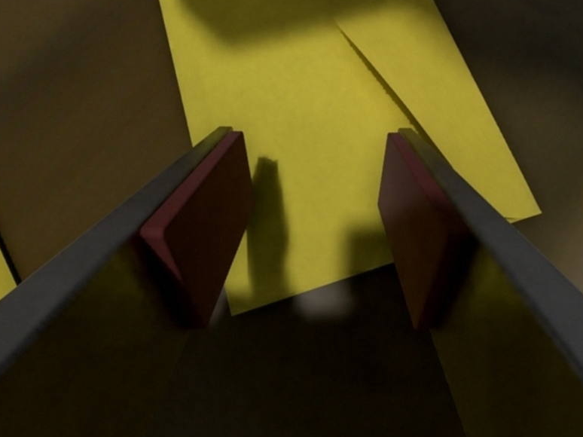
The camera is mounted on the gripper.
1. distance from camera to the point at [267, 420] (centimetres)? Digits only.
8.5
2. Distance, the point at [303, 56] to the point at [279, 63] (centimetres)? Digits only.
1.0
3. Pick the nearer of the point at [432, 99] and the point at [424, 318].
point at [424, 318]
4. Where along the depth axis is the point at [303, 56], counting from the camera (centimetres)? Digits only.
9.8
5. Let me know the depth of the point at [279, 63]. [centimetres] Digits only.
9.9
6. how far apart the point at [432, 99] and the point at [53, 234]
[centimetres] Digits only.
14.1
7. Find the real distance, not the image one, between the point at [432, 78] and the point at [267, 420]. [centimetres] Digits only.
12.7
